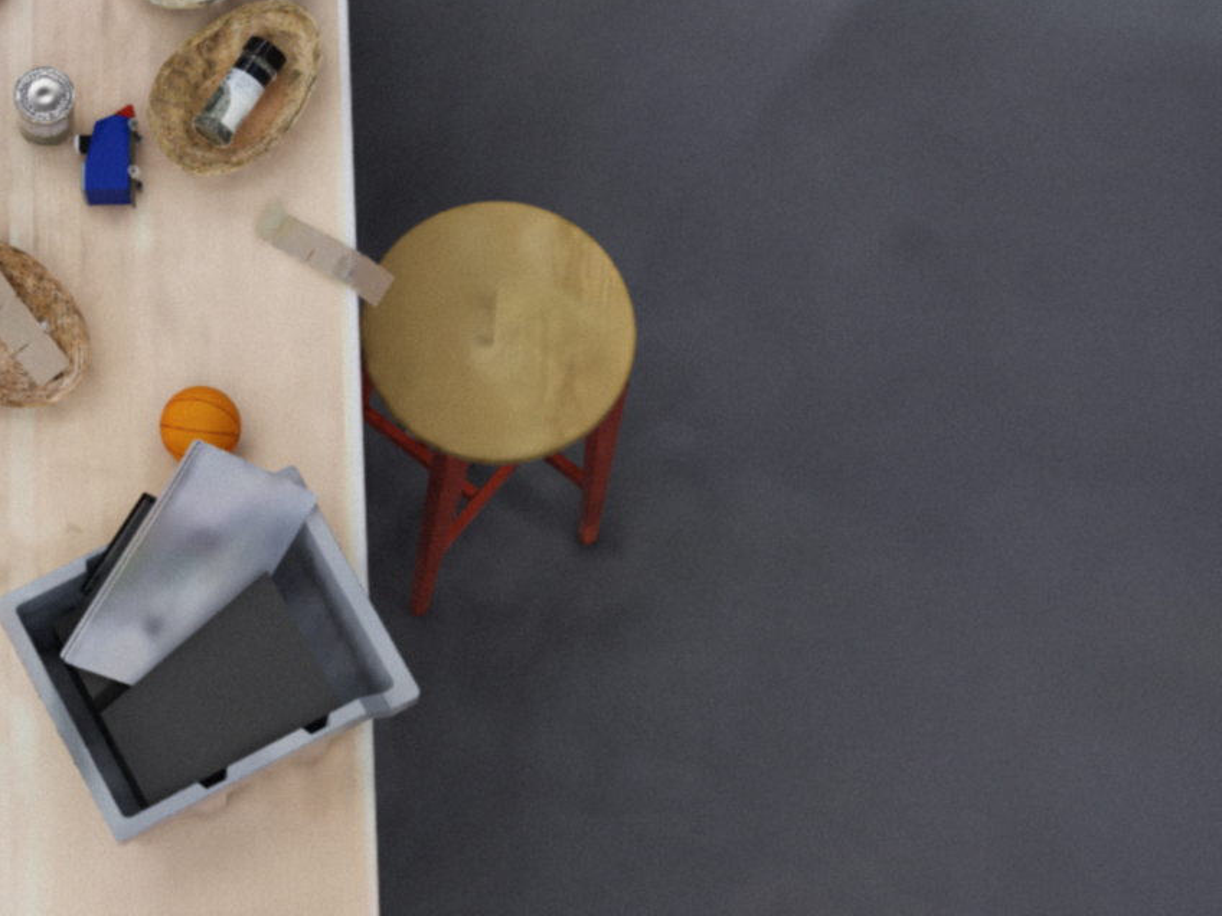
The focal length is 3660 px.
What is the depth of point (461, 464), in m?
4.412
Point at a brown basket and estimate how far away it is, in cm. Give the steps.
Location: (252, 123)
Opposite edges: (167, 155), (309, 12)
Apparent size = √((309 - 167)² + (155 - 12)²) = 202 px
True size ≈ 23.4 cm
Distance = focal length × true size / apparent size = 3660 × 23.4 / 202 = 424.0 cm
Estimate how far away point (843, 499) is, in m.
5.099
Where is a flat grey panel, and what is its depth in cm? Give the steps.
Location: (209, 503)
Opposite edges: (112, 678), (253, 463)
Apparent size = √((253 - 112)² + (678 - 463)²) = 257 px
True size ≈ 26.6 cm
Distance = focal length × true size / apparent size = 3660 × 26.6 / 257 = 378.8 cm
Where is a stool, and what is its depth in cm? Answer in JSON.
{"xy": [463, 307], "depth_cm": 440.4}
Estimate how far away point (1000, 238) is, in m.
5.239
